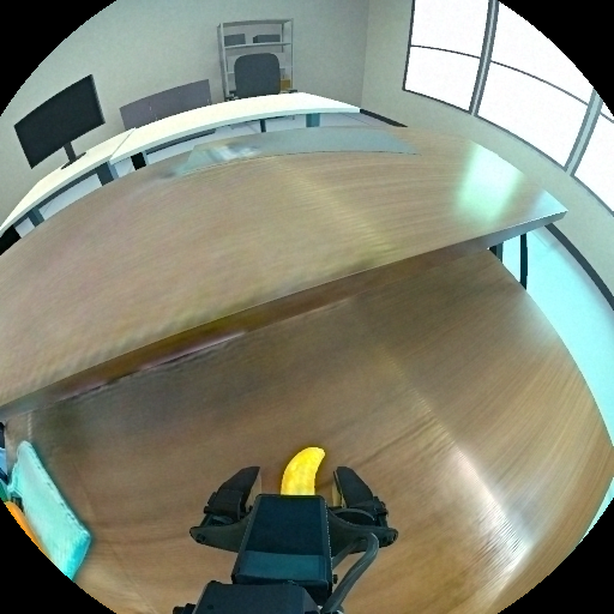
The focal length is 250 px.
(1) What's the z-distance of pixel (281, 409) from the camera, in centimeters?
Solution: 19 cm
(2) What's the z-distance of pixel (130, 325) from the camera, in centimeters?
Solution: 8 cm
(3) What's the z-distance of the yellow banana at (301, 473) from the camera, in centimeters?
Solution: 14 cm
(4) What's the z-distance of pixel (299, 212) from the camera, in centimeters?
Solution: 11 cm
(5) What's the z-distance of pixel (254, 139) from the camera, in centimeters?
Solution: 18 cm
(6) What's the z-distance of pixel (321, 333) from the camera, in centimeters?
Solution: 23 cm
